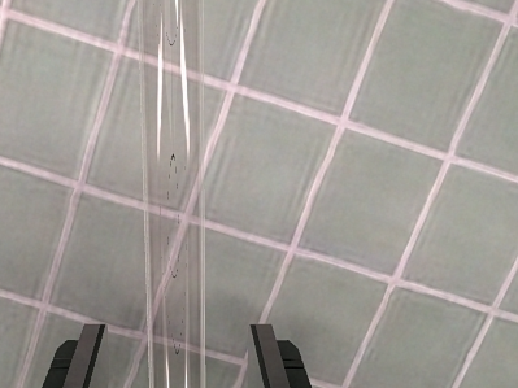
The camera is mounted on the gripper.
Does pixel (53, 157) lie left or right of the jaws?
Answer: Left for pixel (53, 157).
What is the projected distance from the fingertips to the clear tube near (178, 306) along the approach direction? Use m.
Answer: Around 0.015 m to go.
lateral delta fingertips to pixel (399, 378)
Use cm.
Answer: For pixel (399, 378): 8.2 cm to the right.
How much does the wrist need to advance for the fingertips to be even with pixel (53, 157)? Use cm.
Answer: 3.3 cm from the fingertips.
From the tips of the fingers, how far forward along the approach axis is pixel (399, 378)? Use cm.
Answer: Pixel (399, 378) is 3.7 cm ahead.
